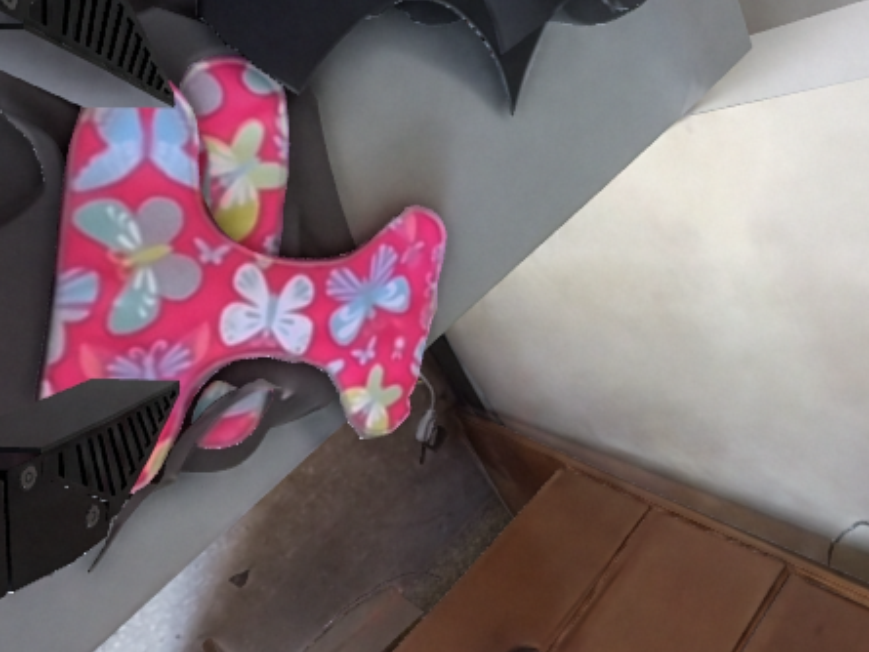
- In the wrist view, how should the gripper be shifted to sit in line with the point at (110, 317)?
a. right: 4.7 centimeters, down: 2.9 centimeters
b. left: 4.7 centimeters, down: 2.9 centimeters
c. right: 4.7 centimeters, up: 2.9 centimeters
d. left: 4.7 centimeters, up: 2.9 centimeters
- b. left: 4.7 centimeters, down: 2.9 centimeters
- In the wrist view, how should the gripper be shifted to sit in line with the point at (36, 274)?
a. left: 7.0 centimeters, down: 1.1 centimeters
b. right: 7.0 centimeters, down: 1.1 centimeters
- a. left: 7.0 centimeters, down: 1.1 centimeters
- By how much should the gripper move forward to bring its tips level with the point at (110, 317)?
a. 3.4 centimeters
b. 6.1 centimeters
- b. 6.1 centimeters
- How far must the end effector move forward until its tips are level with the point at (36, 274)?
a. 4.9 centimeters
b. 8.6 centimeters
c. 14.9 centimeters
- a. 4.9 centimeters
